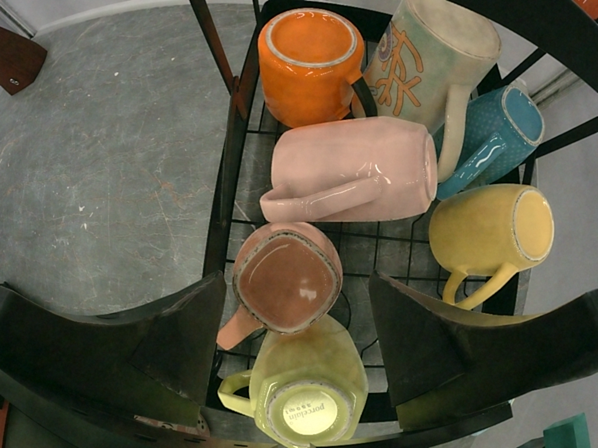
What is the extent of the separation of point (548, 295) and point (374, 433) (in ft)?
1.019

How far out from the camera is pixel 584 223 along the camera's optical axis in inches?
8.40

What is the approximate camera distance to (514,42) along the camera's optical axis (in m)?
0.245

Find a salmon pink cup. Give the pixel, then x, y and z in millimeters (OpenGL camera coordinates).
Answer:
(274, 292), at (-13, -36, -135)

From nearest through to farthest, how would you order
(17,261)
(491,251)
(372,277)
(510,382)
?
(510,382)
(372,277)
(491,251)
(17,261)

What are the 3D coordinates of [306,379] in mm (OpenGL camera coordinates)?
(4, -80, -121)

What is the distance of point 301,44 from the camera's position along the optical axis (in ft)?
0.557

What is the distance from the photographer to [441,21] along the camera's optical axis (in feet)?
0.378

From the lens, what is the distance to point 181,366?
0.260ft

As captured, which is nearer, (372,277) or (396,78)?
(372,277)

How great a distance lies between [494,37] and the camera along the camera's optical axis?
0.115m

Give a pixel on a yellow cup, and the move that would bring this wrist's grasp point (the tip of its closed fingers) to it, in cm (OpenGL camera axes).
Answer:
(518, 225), offset (14.9, 2.2, -0.8)

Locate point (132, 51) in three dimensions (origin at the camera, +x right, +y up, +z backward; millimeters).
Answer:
(-253, 263, -290)

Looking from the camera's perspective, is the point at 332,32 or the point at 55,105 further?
the point at 55,105

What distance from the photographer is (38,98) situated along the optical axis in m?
0.284

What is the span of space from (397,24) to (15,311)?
8.18 inches

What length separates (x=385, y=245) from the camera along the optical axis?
265 millimetres

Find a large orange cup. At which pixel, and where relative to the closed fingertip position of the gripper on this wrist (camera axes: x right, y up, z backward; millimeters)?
(308, 91), offset (8, 121, -51)

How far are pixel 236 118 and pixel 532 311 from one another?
472mm

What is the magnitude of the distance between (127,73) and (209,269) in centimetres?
32.1
